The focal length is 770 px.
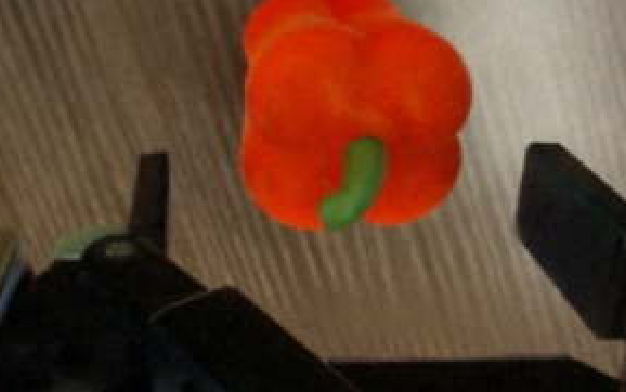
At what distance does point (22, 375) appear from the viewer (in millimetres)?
110

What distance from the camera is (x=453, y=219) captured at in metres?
0.230

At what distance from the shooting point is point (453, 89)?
0.150 metres

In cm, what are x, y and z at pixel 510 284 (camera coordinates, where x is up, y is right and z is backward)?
(-2.5, 5.6, -24.3)

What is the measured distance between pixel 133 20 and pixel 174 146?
0.037 m

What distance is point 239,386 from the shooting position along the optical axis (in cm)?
8.5

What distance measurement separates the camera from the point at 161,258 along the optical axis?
11.3 centimetres

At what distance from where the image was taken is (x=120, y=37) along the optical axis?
19.2cm

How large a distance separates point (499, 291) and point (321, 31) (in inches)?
4.88

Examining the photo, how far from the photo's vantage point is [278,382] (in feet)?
0.281

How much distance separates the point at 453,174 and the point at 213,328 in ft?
0.274

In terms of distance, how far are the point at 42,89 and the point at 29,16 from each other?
0.020 m

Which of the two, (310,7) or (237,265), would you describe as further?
(237,265)

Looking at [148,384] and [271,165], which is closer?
[148,384]

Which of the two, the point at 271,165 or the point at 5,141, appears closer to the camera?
the point at 271,165

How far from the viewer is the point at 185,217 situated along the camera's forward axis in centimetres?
21.7

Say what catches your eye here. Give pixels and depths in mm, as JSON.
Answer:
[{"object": "orange red bell pepper", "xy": [332, 83], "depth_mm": 144}]

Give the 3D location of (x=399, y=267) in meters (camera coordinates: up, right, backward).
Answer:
(-0.020, 0.024, -0.235)
